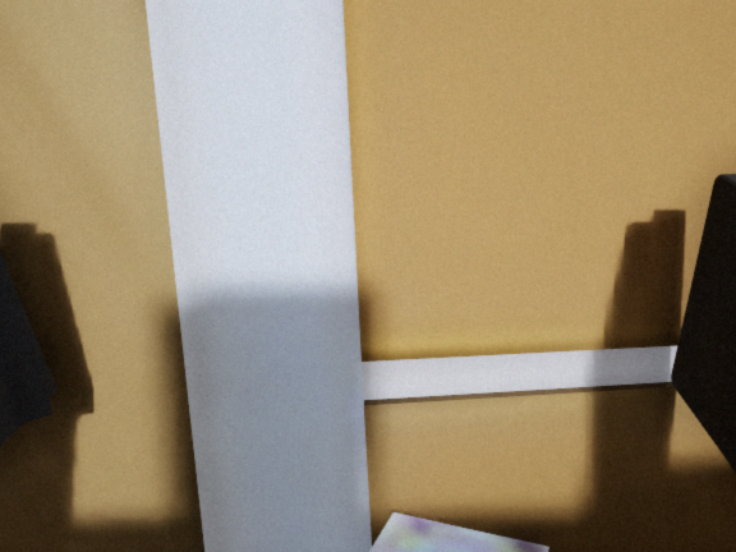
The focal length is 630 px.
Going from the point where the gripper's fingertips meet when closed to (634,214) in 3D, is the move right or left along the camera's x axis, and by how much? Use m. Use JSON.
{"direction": "right", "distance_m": 0.035}

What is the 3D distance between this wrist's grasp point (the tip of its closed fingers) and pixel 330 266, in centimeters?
1.5

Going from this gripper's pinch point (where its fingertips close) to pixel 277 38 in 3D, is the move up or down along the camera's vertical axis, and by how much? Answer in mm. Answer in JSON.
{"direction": "up", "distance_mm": 30}

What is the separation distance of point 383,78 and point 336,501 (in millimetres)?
57

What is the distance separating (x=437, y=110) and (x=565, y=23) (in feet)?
0.060

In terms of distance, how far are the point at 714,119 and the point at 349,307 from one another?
5.2 centimetres

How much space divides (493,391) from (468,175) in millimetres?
30

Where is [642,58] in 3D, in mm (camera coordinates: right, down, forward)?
(33, -26, 74)

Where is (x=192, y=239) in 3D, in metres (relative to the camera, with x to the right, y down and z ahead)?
(-0.022, -0.005, 0.080)

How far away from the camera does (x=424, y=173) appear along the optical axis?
0.253 feet

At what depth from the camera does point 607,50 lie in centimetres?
7.4

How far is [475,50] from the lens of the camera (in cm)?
7.4

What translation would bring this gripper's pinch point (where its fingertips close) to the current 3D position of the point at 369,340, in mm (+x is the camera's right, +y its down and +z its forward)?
(1, 7, 14)

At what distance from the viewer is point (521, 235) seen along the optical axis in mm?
79

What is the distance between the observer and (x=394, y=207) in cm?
7.8

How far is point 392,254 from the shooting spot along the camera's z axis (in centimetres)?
7.9

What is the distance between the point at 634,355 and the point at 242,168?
0.058 metres

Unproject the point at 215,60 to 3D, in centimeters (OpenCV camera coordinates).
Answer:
(-1.8, -2.6, 7.6)

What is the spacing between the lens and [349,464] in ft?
0.286

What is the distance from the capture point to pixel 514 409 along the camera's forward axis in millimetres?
83

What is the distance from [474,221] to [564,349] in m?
0.021

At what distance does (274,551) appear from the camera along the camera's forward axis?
0.293 ft
